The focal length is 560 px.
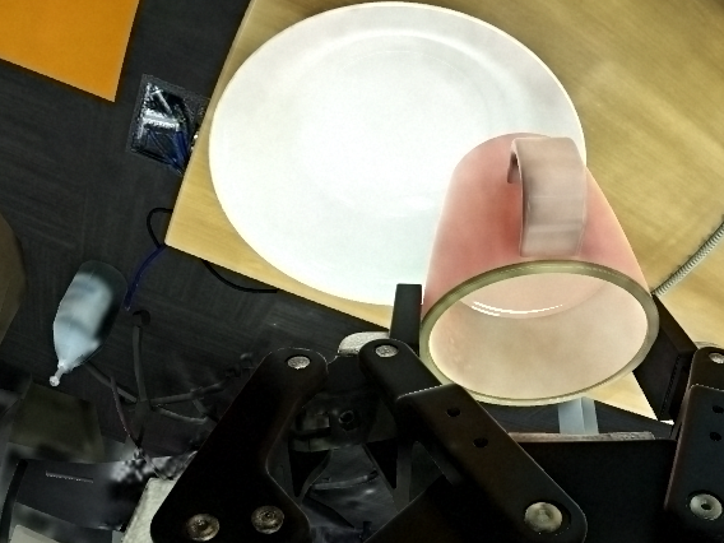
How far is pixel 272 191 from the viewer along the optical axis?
0.26m

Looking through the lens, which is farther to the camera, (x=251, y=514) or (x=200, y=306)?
(x=200, y=306)

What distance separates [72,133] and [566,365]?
4.240ft

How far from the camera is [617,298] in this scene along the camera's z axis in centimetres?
15.7

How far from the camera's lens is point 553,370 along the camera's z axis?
0.550 feet

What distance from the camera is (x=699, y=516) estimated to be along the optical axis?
6.4 cm

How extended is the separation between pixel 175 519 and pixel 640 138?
26.5 centimetres

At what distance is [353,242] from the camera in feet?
0.94

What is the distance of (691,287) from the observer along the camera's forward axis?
327mm

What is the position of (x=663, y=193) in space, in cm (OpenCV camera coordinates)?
(16.5, -4.4, 27.4)

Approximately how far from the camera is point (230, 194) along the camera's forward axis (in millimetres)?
243

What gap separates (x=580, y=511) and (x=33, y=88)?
1346mm

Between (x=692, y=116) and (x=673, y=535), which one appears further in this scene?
(x=692, y=116)

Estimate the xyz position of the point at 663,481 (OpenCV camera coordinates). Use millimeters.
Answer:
(51, 36, 80)

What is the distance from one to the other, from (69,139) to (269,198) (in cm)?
115.8

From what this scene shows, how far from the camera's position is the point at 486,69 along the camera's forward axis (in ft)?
0.72

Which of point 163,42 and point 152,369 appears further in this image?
point 152,369

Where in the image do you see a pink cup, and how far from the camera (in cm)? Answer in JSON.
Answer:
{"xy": [581, 315], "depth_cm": 17.1}
